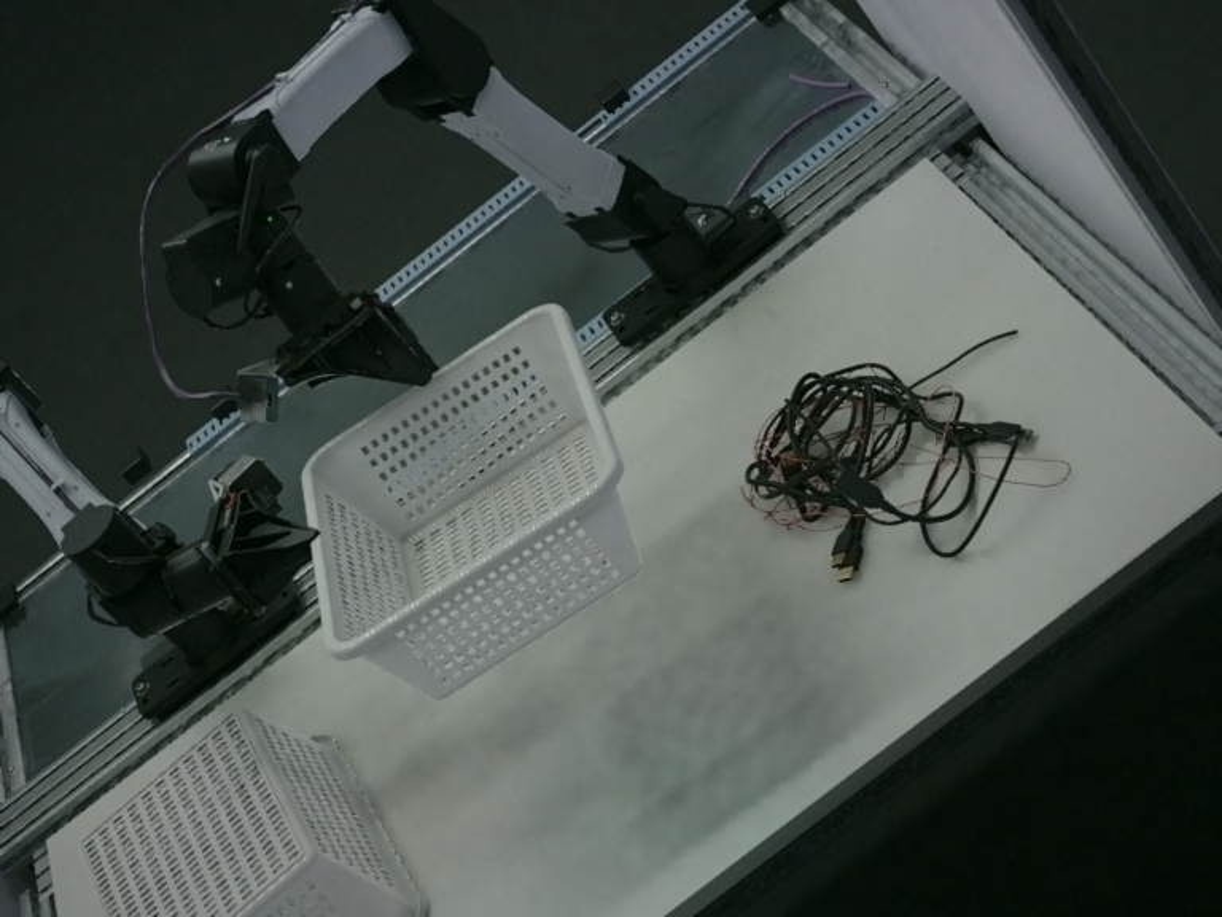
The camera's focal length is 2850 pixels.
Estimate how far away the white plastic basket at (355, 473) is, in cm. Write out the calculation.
Actual size ≈ 27.3 cm
Edge pixels: (320, 612), (610, 426)
Apparent size = √((610 − 320)² + (612 − 426)²) = 345 px
Depth = focal length × actual size / apparent size = 2850 × 27.3 / 345 = 225.5 cm
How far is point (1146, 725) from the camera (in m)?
3.18
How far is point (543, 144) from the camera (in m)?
2.68
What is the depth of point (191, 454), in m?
3.27
